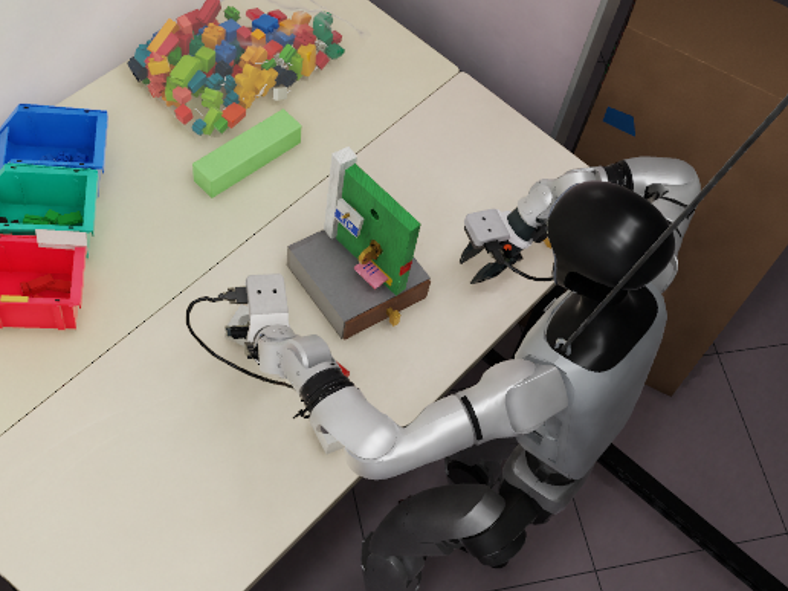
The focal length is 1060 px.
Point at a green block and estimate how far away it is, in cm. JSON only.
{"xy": [260, 136], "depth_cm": 166.5}
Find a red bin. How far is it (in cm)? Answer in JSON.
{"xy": [8, 254], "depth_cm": 148.5}
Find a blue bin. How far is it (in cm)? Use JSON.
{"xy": [57, 132], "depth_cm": 160.3}
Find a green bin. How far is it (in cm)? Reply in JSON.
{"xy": [55, 193], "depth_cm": 155.9}
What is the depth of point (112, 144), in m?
1.657
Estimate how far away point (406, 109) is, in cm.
180.6
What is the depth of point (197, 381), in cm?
150.7
